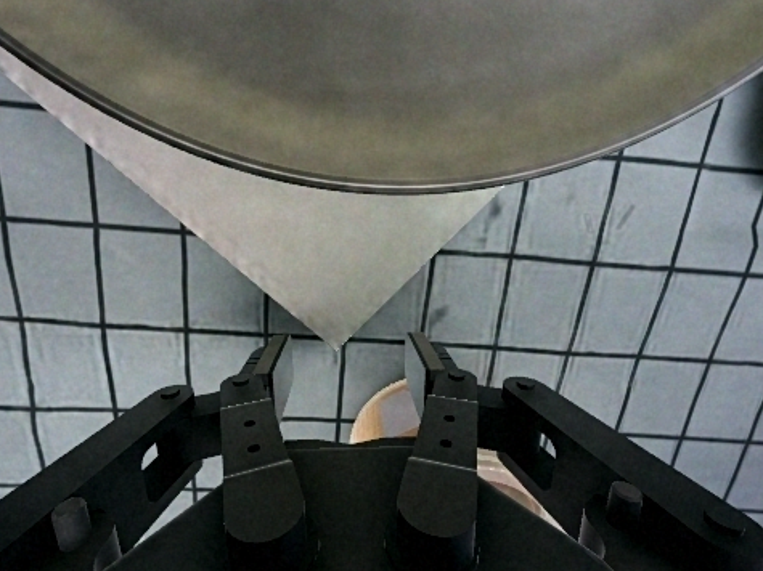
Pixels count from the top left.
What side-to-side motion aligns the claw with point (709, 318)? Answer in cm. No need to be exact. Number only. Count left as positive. -18
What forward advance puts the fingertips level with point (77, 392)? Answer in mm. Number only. 28
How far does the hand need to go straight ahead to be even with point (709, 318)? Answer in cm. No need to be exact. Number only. 3
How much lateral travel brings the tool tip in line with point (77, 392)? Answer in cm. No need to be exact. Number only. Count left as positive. 14
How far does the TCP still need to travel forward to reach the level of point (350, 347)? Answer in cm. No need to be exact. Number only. 3
